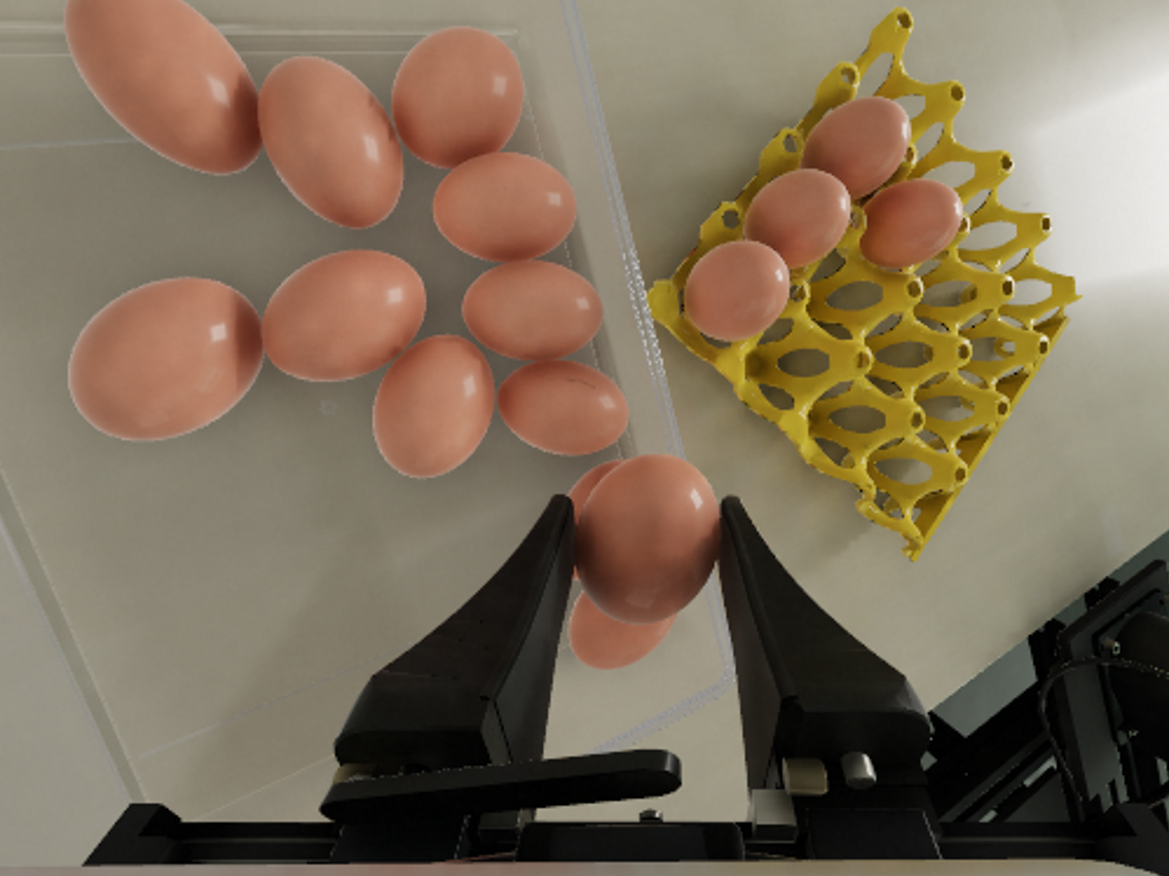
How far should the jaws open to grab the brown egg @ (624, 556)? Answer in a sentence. The width of the brown egg @ (624, 556) is 41 mm.
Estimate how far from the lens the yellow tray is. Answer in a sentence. The camera is separated from the yellow tray by 245 mm.
